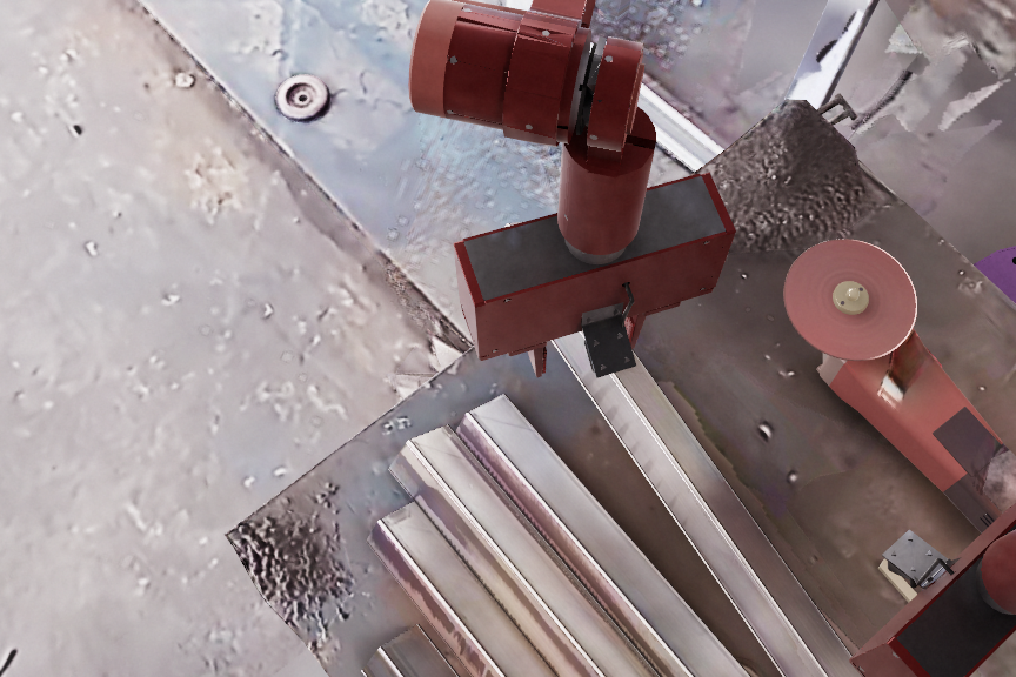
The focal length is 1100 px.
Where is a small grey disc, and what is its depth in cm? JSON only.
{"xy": [316, 100], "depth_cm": 192.6}
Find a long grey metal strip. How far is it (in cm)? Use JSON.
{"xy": [719, 517], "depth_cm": 86.3}
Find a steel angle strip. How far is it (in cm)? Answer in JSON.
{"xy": [536, 602], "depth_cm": 82.7}
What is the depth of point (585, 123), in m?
0.515
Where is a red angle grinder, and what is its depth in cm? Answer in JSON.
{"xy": [883, 361], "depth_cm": 88.0}
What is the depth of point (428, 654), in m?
0.833
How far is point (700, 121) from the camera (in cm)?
194.7
